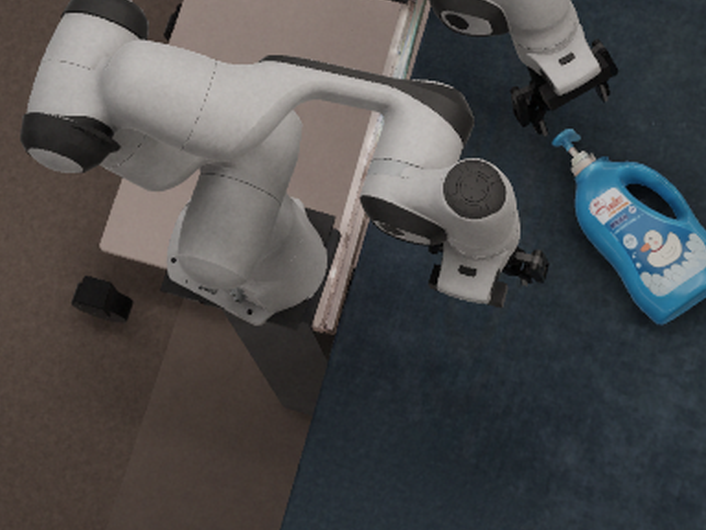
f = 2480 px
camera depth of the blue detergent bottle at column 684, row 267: 3.32 meters
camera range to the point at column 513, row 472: 3.34 meters
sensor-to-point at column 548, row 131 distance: 3.46 meters
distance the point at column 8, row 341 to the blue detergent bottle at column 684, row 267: 1.39 meters
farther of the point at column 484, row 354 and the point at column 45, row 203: The point at column 45, row 203
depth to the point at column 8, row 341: 4.24 meters
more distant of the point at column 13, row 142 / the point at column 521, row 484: The point at column 13, row 142
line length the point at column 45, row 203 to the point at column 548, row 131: 1.17 meters
